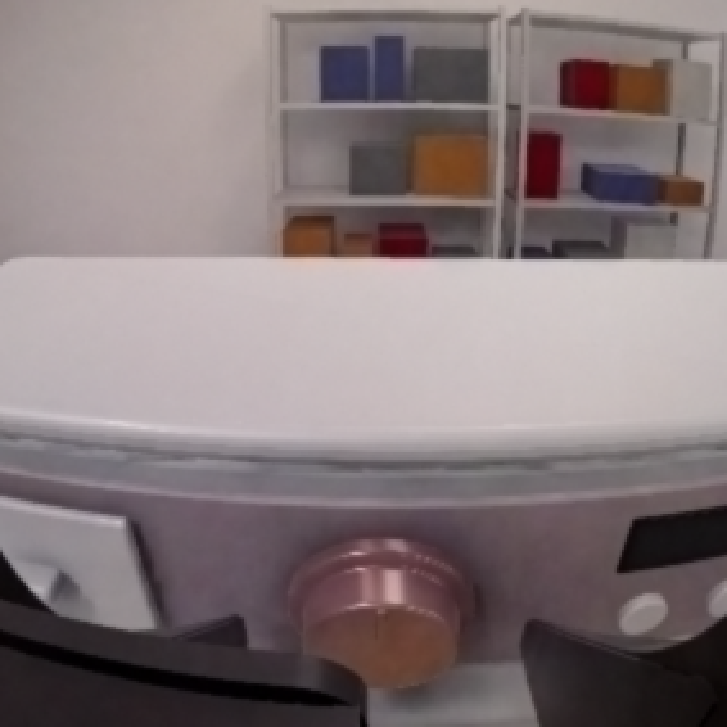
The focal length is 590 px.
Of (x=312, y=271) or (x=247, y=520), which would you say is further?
(x=312, y=271)

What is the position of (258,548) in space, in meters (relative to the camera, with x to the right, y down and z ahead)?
(-0.027, 0.048, 0.147)

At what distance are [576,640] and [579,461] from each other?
4.6 cm

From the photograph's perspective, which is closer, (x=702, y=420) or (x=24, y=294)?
(x=702, y=420)

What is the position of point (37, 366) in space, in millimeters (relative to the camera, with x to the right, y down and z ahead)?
(-96, 4, 156)

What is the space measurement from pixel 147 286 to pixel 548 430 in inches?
6.40

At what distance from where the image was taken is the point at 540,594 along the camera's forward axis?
0.154 m

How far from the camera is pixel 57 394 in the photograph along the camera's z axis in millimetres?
143

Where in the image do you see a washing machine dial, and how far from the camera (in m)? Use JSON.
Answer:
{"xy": [353, 597], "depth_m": 0.132}

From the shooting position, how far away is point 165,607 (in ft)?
0.529

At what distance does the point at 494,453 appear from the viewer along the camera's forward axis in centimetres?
13.2

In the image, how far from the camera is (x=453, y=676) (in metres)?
0.172

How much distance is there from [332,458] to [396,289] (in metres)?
0.101

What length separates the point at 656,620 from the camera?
156 millimetres

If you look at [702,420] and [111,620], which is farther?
[111,620]

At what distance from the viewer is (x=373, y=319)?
0.192 m

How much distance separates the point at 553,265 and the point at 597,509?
0.134 meters

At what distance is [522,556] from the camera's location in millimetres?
146
